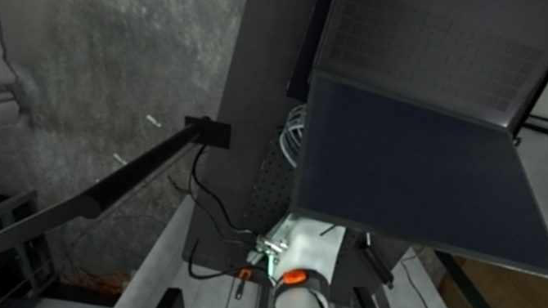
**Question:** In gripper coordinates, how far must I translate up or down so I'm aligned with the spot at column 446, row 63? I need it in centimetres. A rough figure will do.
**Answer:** Up 16 centimetres

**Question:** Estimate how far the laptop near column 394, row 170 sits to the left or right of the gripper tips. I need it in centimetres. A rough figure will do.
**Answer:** Right 15 centimetres

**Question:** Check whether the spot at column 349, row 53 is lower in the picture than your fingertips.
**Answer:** No

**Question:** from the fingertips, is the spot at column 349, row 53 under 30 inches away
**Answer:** Yes

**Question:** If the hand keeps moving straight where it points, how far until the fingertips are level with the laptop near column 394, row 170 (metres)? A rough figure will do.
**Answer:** Roughly 0.18 metres

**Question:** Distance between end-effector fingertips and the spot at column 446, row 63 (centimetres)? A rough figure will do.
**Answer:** Roughly 41 centimetres

